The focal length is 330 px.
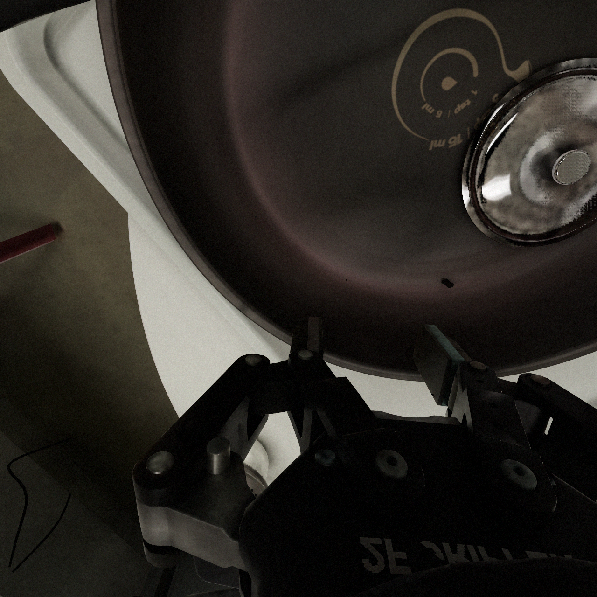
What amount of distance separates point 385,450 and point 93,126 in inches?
8.66

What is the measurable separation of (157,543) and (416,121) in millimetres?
211

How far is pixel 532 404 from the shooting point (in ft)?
0.359

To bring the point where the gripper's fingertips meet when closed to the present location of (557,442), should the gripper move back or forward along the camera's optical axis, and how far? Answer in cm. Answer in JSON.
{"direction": "back", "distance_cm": 6.8}

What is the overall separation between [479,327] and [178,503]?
0.205 metres

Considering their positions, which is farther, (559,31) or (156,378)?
(156,378)

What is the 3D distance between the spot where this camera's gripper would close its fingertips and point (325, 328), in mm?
43

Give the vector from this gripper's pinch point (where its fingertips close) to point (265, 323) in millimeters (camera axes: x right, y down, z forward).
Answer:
(-54, -5, 17)

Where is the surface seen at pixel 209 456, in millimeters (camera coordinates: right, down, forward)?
(-21, 37, 77)

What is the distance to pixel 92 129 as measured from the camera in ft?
0.600

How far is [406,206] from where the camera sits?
202 millimetres

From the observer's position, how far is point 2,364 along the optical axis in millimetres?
1290

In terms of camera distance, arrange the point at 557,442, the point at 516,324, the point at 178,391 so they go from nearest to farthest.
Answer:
the point at 557,442 < the point at 516,324 < the point at 178,391

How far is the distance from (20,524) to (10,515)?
12.12 inches

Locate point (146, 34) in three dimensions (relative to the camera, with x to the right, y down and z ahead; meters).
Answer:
(-0.066, -0.115, 0.142)

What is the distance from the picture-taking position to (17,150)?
900 mm

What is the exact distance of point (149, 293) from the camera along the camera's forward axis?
0.253 m

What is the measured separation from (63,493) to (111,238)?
1.297 meters

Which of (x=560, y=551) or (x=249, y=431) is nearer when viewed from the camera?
(x=560, y=551)

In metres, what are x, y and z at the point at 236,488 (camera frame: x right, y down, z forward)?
(-0.014, 0.044, 0.075)

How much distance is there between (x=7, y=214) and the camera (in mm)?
990

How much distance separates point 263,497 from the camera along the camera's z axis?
0.068m

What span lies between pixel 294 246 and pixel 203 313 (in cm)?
9.6

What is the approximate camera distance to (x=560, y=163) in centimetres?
16.6

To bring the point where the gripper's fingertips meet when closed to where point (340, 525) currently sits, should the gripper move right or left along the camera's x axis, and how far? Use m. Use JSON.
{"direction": "left", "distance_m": 0.027}

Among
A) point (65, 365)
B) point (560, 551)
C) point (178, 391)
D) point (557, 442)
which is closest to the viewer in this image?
point (560, 551)

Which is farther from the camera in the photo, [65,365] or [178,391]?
[65,365]
